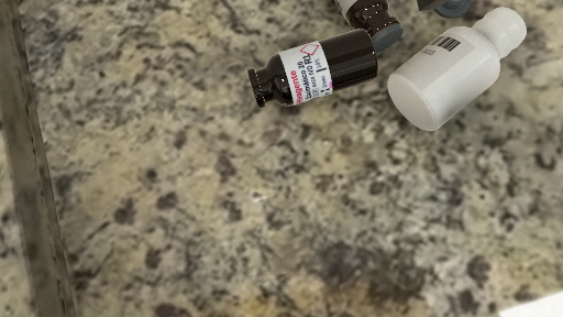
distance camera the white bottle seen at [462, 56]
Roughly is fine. approx. 19 centimeters
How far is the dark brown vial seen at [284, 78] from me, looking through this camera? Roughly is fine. approx. 20 centimeters
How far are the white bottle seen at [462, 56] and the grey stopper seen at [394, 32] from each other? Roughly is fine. approx. 4 centimeters
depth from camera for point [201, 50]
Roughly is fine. approx. 23 centimeters
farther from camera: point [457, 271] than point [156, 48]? no
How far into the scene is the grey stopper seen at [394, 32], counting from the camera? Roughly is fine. approx. 21 centimeters
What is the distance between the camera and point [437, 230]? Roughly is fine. approx. 20 centimeters
